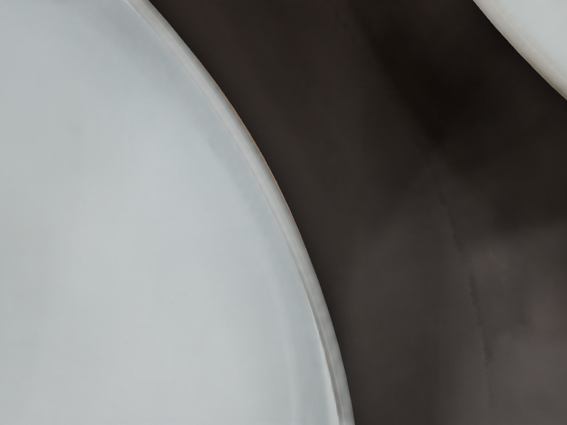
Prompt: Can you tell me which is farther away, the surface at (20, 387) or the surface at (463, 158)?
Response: The surface at (20, 387).

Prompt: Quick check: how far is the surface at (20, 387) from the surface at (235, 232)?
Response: 5.1 cm.

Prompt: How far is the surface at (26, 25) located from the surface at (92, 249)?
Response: 3.5 cm.

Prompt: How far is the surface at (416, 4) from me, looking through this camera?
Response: 11.4 cm.

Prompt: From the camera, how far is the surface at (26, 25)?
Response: 12.7 cm.

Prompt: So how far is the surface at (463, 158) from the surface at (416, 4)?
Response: 2.2 cm.

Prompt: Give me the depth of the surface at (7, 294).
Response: 14.2 cm.

